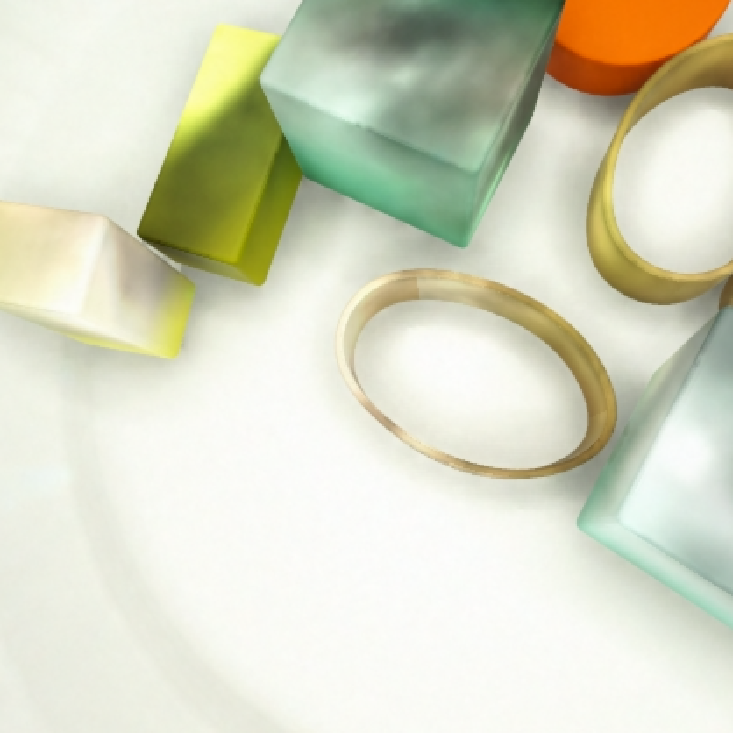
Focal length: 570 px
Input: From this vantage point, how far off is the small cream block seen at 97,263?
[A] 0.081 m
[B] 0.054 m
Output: [A] 0.081 m
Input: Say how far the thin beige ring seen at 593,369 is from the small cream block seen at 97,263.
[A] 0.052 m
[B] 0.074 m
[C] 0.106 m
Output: [B] 0.074 m
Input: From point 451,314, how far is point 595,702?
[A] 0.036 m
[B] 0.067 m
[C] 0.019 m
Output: [B] 0.067 m
